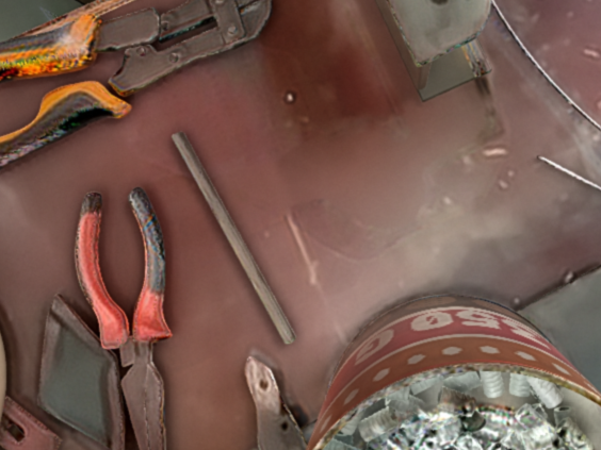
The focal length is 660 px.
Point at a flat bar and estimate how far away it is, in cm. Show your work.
Location: (240, 247)
Opposite edges: (177, 133), (291, 342)
Size in the image = √((291 − 177)² + (342 − 133)²) = 238 px
Actual size ≈ 13.9 cm
Depth = focal length × actual size ÷ size in the image = 660 × 13.9 ÷ 238 = 38.5 cm
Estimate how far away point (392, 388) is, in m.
0.225
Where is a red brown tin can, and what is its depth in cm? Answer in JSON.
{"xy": [408, 333], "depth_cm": 30.0}
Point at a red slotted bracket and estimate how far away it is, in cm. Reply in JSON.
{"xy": [17, 417], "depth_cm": 38.5}
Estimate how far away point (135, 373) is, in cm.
37.8
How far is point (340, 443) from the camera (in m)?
0.300
